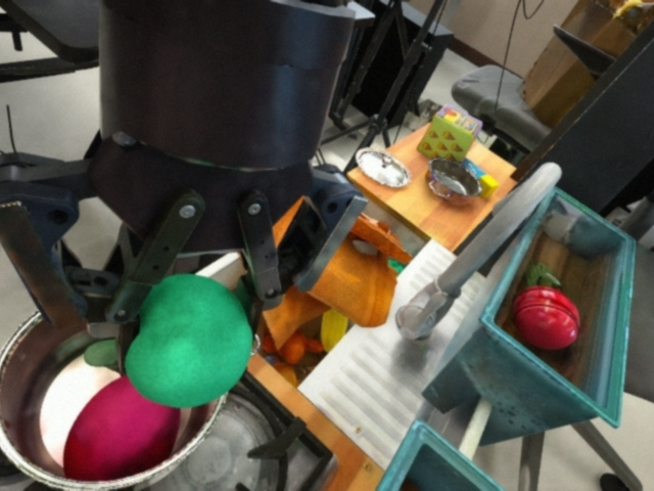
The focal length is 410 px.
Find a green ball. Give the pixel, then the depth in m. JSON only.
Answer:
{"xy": [168, 352], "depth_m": 0.175}

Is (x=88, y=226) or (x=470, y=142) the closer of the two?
(x=470, y=142)

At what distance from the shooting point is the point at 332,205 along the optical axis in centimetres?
18.5

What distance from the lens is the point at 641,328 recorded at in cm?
80.0

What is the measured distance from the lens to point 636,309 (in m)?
0.85

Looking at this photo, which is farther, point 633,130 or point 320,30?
point 633,130

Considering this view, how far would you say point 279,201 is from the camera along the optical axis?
0.17 metres

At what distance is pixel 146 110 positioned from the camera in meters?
0.11

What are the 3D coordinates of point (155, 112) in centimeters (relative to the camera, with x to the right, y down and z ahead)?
(-4.6, -3.6, 10.9)

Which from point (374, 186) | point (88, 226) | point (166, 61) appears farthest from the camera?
point (88, 226)

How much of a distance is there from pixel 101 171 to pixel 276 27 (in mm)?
72

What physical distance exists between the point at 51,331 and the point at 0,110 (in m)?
1.38

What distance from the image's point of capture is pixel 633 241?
16.77 inches

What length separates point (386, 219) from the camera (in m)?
0.64

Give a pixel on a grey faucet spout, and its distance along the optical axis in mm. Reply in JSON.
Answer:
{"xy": [547, 176], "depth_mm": 345}

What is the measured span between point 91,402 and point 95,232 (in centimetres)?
96.5

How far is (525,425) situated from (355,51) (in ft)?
5.30

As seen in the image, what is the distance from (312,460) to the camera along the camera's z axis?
324mm

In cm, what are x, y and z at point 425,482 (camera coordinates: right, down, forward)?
(5.1, 12.3, 21.4)

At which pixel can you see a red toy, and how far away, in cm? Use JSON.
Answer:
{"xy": [541, 320], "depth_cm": 31.6}
